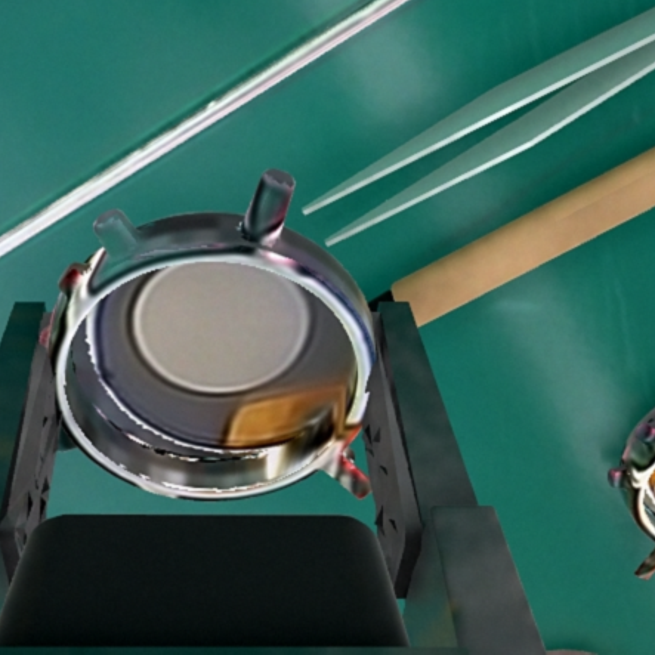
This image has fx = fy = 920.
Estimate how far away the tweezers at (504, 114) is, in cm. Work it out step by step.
True span ≈ 1.2 cm
Endpoints: (491, 88), (522, 150)
Span in pixels = √((522 - 491)² + (150 - 88)²) = 69 px
Depth = focal length · true span / span in pixels = 920 · 1.2 / 69 = 16.0 cm
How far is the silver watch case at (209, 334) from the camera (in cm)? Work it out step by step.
True span ≈ 4.6 cm
Endpoints: (40, 337), (373, 333)
Span in pixels = √((373 - 40)² + (337 - 333)²) = 333 px
Depth = focal length · true span / span in pixels = 920 · 4.6 / 333 = 12.7 cm
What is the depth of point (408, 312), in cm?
13.4
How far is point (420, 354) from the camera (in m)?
0.127
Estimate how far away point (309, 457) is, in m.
0.140
